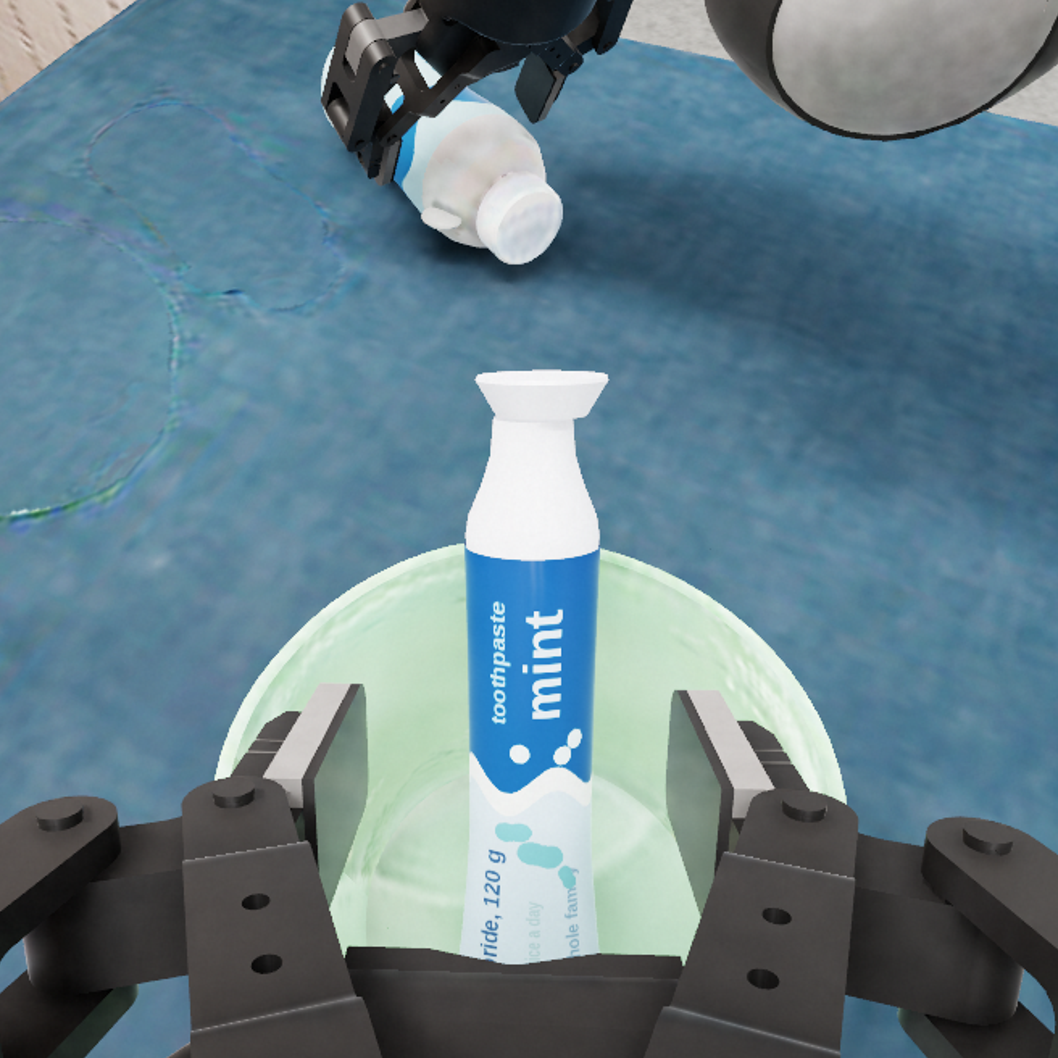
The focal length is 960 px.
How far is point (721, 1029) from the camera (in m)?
0.066
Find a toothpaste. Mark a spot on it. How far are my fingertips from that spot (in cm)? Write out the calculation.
Where the fingertips would meet: at (516, 751), depth ≈ 15.4 cm
Toothpaste: at (547, 686), depth ≈ 23.8 cm
Forward = object depth - fingertip depth = 23.8 - 15.4 = 8.4 cm
Right of the fingertips ≈ 1.1 cm
Down from the fingertips ≈ -0.5 cm
Total distance = sqrt(forward^2 + right^2 + down^2) = sqrt(8.4^2 + 1.1^2 + (-0.5)^2) = 8.5 cm
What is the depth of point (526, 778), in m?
0.248
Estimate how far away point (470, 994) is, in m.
0.082
